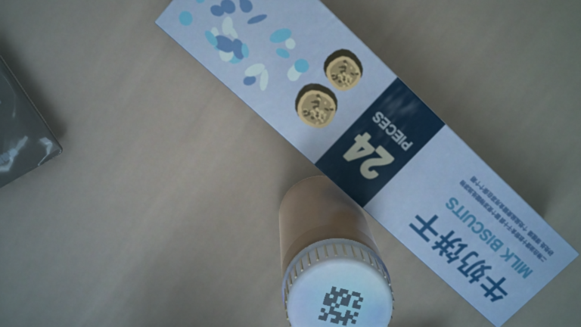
Input: Need depth of the spot at (273, 38) from the camera.
1) 152 mm
2) 281 mm
Output: 2)
Input: Find the distance between the spot at (309, 134) and the spot at (345, 231).
1) 32 mm
2) 52 mm
3) 84 mm
Output: 2)
Input: Say which is more distant from the camera: the spot at (309, 134) or the spot at (345, 310).
1) the spot at (309, 134)
2) the spot at (345, 310)
Output: 1)
Input: For this image, determine the depth of the spot at (349, 298).
1) 886 mm
2) 465 mm
3) 244 mm
Output: 3)
Input: For this image, determine the depth of the spot at (345, 231).
1) 1054 mm
2) 267 mm
3) 2094 mm
4) 530 mm
Output: 2)
Input: In three-dimensional space, how far apart are the spot at (349, 298) and the spot at (418, 247)?
1) 79 mm
2) 169 mm
3) 116 mm
4) 54 mm
Output: 1)
Input: Depth reading at the spot at (228, 1)?
1) 391 mm
2) 276 mm
3) 137 mm
4) 194 mm
Output: 2)
Input: Find the distance between the spot at (418, 247) and the camera.
1) 312 mm
2) 177 mm
Output: 1)
